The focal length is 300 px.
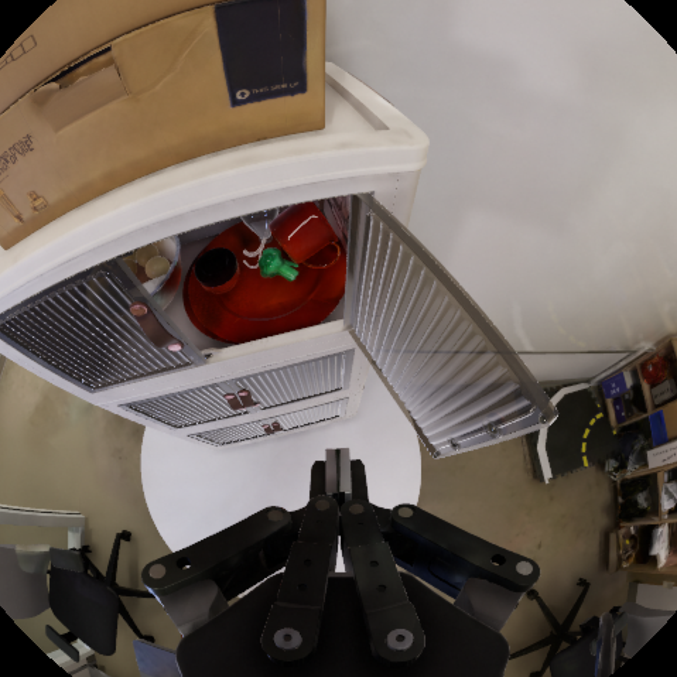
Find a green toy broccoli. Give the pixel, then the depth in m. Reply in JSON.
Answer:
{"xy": [272, 269], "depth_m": 0.412}

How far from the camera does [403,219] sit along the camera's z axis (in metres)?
0.227

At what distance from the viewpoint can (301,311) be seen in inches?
16.25

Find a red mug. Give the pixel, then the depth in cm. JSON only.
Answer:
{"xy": [300, 232], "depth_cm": 38.6}

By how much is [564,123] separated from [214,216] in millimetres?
590

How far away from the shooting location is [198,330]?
41.6 centimetres

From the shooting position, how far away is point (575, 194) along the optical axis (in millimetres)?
456

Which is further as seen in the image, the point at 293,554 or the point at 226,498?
the point at 226,498

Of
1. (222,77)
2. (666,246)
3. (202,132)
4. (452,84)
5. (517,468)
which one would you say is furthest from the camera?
(517,468)

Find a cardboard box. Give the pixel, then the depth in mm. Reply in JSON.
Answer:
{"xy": [43, 171], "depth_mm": 116}

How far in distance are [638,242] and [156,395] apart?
1.187 metres

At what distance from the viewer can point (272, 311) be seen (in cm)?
42.3

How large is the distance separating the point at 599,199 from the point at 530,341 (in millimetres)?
741

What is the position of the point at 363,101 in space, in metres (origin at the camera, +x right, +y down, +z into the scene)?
(0.021, -0.202, 0.200)

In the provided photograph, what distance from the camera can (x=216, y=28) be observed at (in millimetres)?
94

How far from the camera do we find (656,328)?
3.044 feet

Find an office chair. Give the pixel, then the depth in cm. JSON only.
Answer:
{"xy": [110, 573], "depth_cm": 97.2}

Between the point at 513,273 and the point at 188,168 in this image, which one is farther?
the point at 513,273

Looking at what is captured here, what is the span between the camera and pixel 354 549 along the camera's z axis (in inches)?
3.00

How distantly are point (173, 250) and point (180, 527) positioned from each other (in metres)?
0.813

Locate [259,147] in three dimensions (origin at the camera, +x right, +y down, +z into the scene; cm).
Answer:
(-5.0, -12.0, 15.9)

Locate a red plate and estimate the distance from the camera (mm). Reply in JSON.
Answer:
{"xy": [187, 308], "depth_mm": 414}
